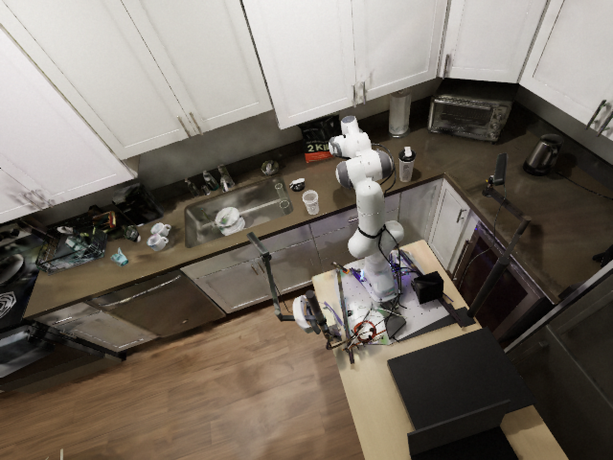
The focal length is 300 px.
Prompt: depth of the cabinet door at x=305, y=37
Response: Estimated at 1.35 m.

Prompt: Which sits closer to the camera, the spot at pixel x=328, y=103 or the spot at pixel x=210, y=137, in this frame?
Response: The spot at pixel x=328, y=103 is closest.

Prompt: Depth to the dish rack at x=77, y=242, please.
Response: That's 1.95 m.

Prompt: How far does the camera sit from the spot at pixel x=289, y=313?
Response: 2.46 m, roughly.

